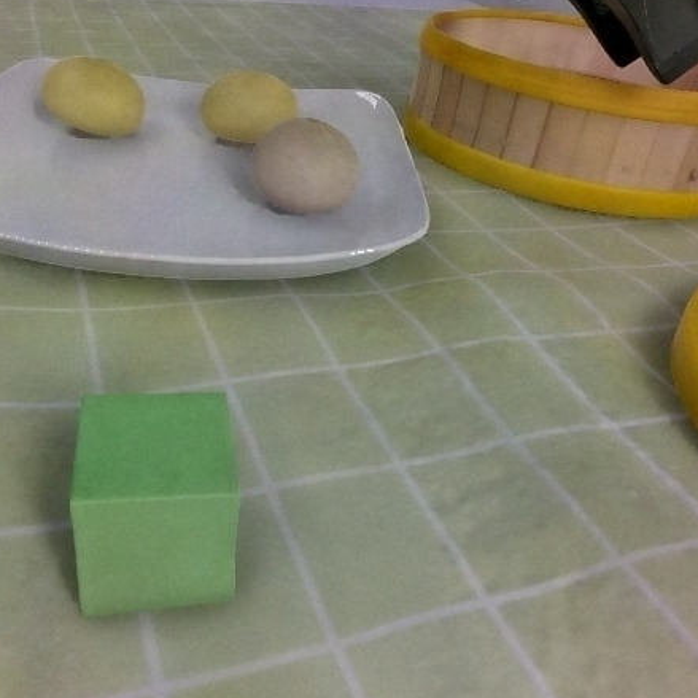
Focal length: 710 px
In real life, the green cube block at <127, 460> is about forty-eight millimetres long.
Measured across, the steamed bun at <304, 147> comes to fifty millimetres.
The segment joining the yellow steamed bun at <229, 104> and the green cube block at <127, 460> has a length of two hundred seventy-two millimetres.
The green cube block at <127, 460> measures thirty-three millimetres across.
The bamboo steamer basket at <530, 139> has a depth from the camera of three hundred eighty-four millimetres.
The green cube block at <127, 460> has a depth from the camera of one hundred fifty millimetres.
